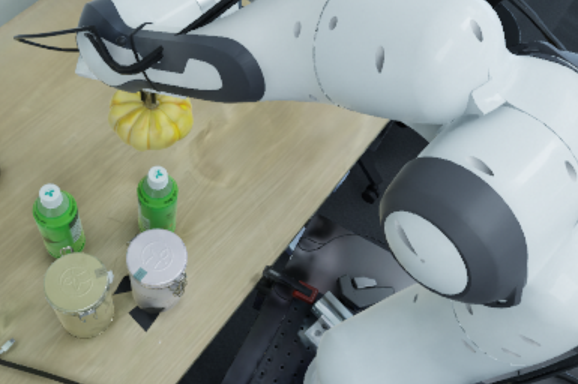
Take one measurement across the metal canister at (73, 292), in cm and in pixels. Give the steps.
Real size: about 9.4 cm
Edges: (43, 292), (111, 292)
Apparent size = 111 - 43 = 68 px
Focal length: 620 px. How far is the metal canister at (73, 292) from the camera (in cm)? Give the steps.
Depth = focal length * real size / apparent size = 620 * 9.4 / 68 = 85.7 cm
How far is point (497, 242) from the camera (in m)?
0.37
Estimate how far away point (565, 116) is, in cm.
41.1
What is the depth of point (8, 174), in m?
1.15
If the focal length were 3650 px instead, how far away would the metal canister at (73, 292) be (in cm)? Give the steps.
Depth = focal length * real size / apparent size = 3650 * 9.4 / 68 = 504.6 cm
